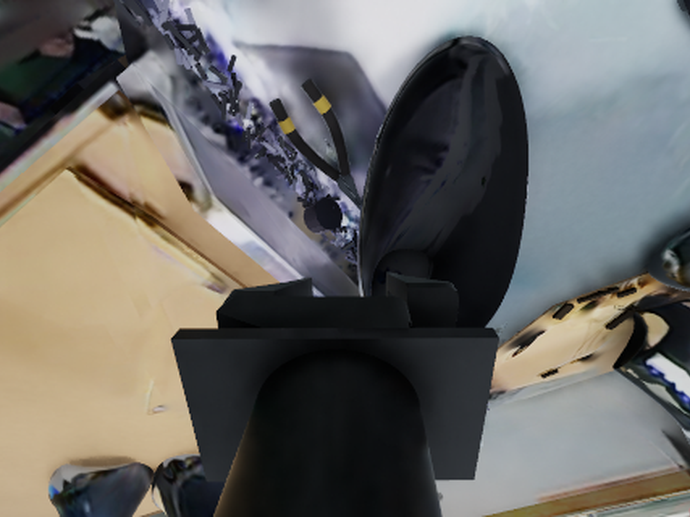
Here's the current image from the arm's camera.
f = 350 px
Q1. The surface at (x=217, y=487) is how far from the camera?
A1. 602 mm

Q2. So how far away from us is the dark pliers @ (x=341, y=176) in this picture?
A2. 289 mm

Q3. From the viewpoint of this shot, is the surface at (x=417, y=168) under 400 mm away?
A3. Yes

Q4. If I'm looking through this camera, how far away is the surface at (x=65, y=162)?
A4. 273 mm

Q5. How far back is the surface at (x=70, y=328) relative to the surface at (x=343, y=488), as seen by the camera?
A5. 320 mm

Q6. Estimate the camera's range to the surface at (x=412, y=123).
A6. 259 mm

Q7. Where along the depth axis is the surface at (x=157, y=294), counting from the camera?
A7. 362 mm

